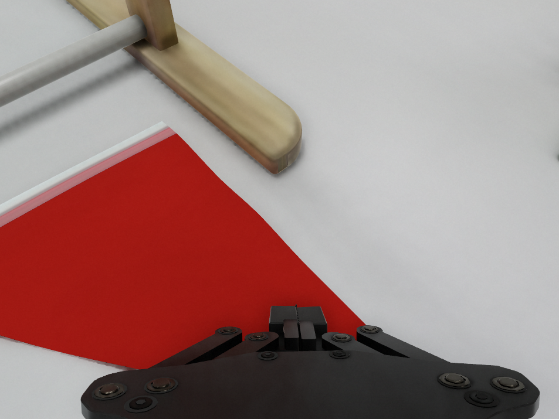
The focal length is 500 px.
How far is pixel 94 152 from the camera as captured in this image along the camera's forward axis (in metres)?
0.227

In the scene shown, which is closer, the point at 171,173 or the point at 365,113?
the point at 171,173

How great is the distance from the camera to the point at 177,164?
0.715 feet

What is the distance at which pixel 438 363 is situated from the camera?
10.9 cm

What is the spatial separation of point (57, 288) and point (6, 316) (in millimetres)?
19

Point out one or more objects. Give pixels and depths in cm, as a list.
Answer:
- wooden stand (273,147): 21.3 cm

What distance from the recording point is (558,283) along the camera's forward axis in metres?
0.184

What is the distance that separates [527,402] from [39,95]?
251 millimetres

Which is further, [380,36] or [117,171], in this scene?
[380,36]

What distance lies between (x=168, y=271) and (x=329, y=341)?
7.9 cm

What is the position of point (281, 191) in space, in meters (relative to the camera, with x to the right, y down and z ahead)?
(0.001, -0.008, 0.212)

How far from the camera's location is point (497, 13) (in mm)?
295

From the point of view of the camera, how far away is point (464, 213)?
204mm

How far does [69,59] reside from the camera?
23.5 cm

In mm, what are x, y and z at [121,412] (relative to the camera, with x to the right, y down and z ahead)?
(-29, 37, 91)

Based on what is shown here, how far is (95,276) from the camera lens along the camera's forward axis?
0.608 ft

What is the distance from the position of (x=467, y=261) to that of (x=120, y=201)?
0.460 ft

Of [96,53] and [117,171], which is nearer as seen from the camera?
[117,171]
